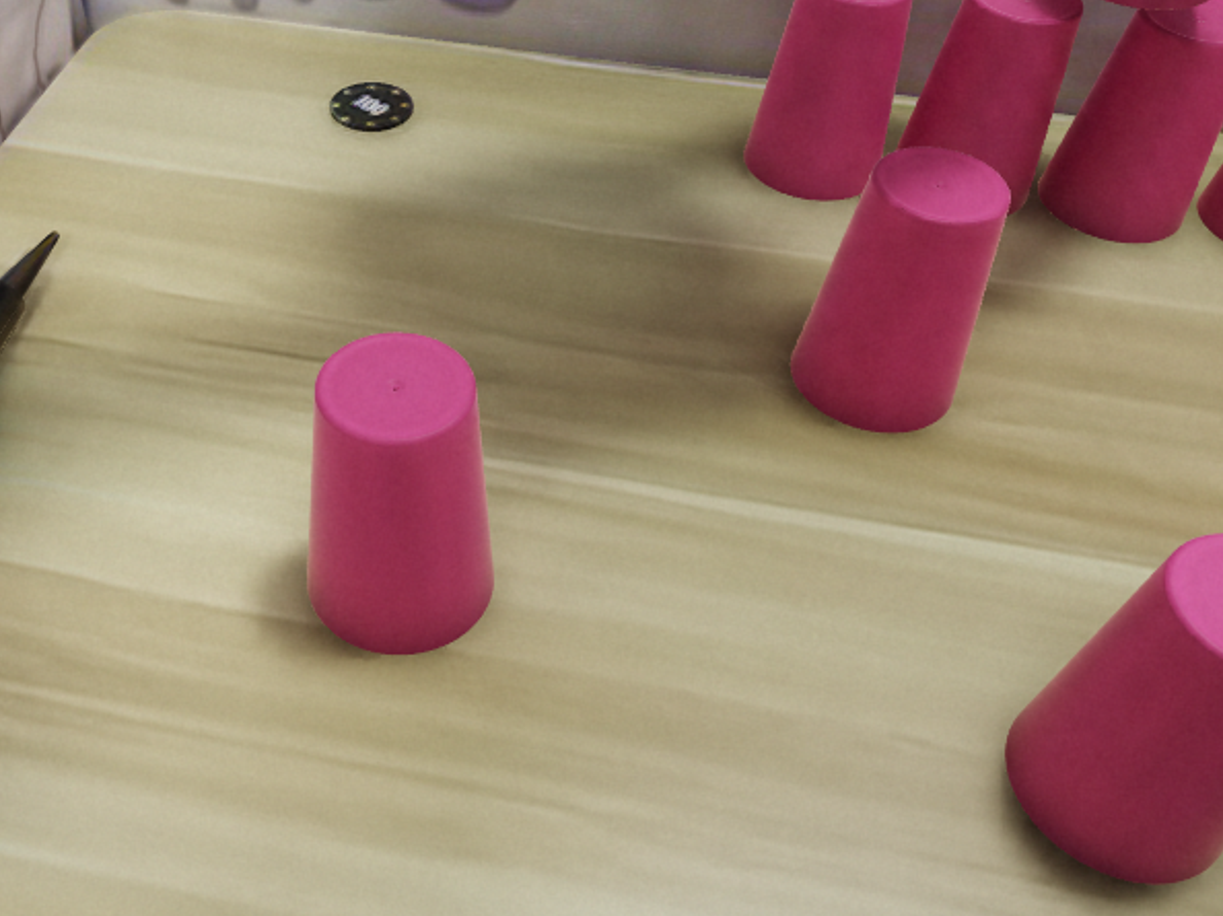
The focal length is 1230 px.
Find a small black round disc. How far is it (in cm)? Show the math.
Position in the image: (377, 116)
Opposite edges: (329, 107), (413, 107)
Span in pixels = 413 - 329 = 84 px
Physical span ≈ 3.9 cm
Distance = focal length * physical span / span in pixels = 1230 * 3.9 / 84 = 57.1 cm
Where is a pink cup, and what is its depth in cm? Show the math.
Position in the image: (433, 560)
Opposite edges: (400, 331), (400, 654)
Span in pixels = 654 - 331 = 323 px
Physical span ≈ 9.7 cm
Distance = focal length * physical span / span in pixels = 1230 * 9.7 / 323 = 36.9 cm
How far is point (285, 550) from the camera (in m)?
0.398
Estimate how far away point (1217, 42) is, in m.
0.456
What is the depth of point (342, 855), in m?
0.329
